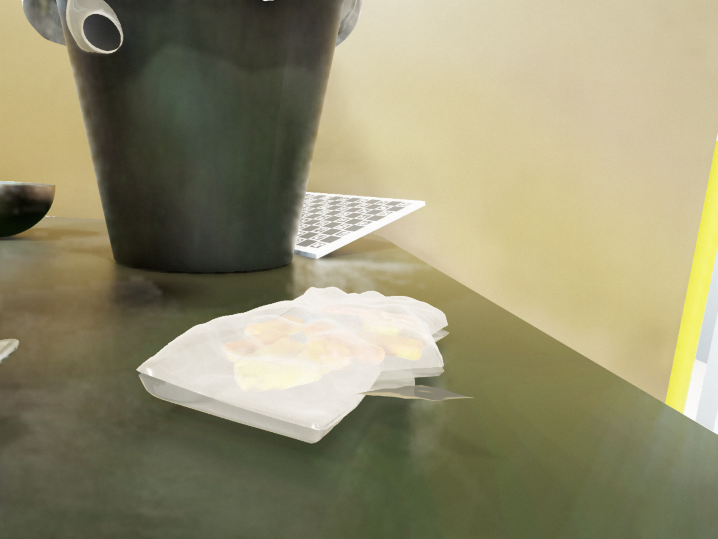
What depth does the camera see the clear plastic packet @ (325, 358) at? Reply in plain English.
Approximately 16.0 centimetres.
Find the distance between the point at (601, 165) and the camera. Reply in plain English.
Estimated at 87.7 centimetres.
Of the point at (595, 5) and the point at (276, 468), which has the smaller depth? Reply in plain English.
It's the point at (276, 468).
Find the real distance, not the image one, between the point at (601, 165) and the clear plastic packet @ (325, 358). Reply in plain English.
About 89.9 centimetres, straight-line.
